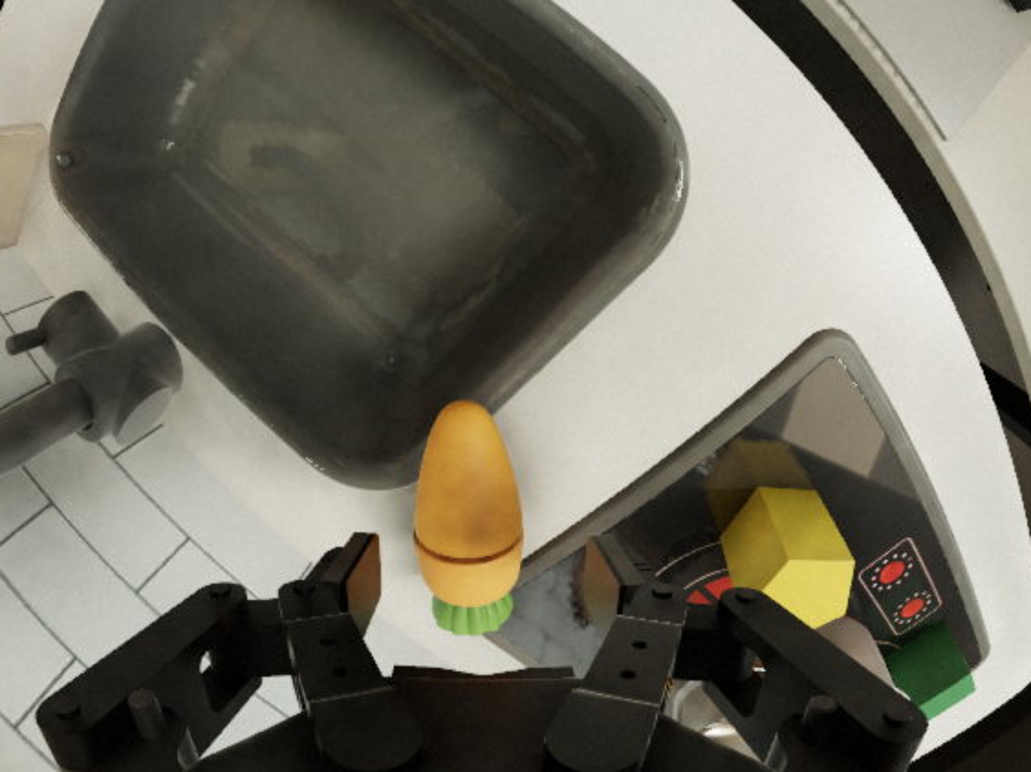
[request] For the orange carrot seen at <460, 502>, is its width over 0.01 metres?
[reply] yes
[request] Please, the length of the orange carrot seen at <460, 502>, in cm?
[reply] approximately 4.8 centimetres
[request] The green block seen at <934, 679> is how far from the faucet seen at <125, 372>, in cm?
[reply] approximately 38.1 centimetres
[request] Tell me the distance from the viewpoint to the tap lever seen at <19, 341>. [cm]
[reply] approximately 14.0 centimetres
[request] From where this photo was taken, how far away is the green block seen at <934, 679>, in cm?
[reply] approximately 14.8 centimetres
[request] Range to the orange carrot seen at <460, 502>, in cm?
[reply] approximately 14.9 centimetres
